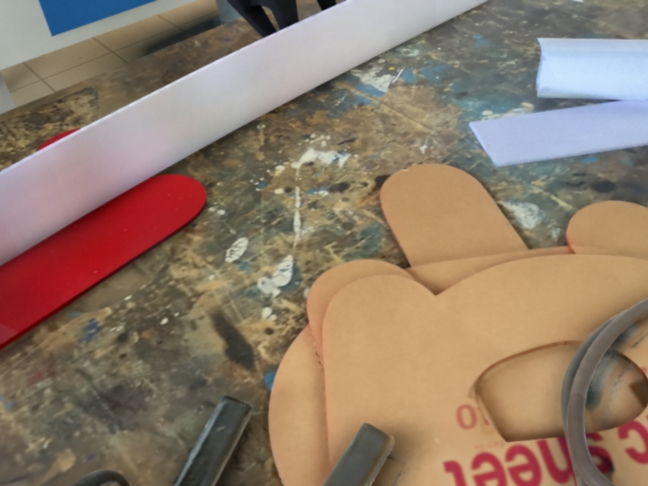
Give the 3D distance separating the spot at <532, 76> and the red white strip at <51, 254>. Tell me briefly.
Answer:
About 373 mm, straight-line.
How far does the white rolled sheet at <592, 60> lie from the point of view of this shot? Tell me briefly.
Answer:
Maybe 488 mm.
Estimate the camera's range to the grey-brown cable at <576, 422>. Tell me briefly.
Answer:
Somewhere near 281 mm.
How much greater is the camera distance to the spot at <532, 76> than to the red white strip at <51, 254>? Tell me briefly.
Answer:
Around 113 mm, I think.
farther from camera: the spot at <247, 350> or the flat white strip at <556, 134>? Answer in a sentence.
Answer:
It would be the flat white strip at <556, 134>.
What's the distance from my viewpoint to the spot at <7, 332>? Tell me briefly.
Answer:
394 mm or so.
Which is the more distant of the spot at <346, 453> and the spot at <534, 121>? Answer in a sentence.
Answer:
I'd go with the spot at <534, 121>.
Give an estimate of the distance between the white rolled sheet at <592, 60> and the spot at <346, 453>. Tell me briefly.
Answer:
approx 338 mm
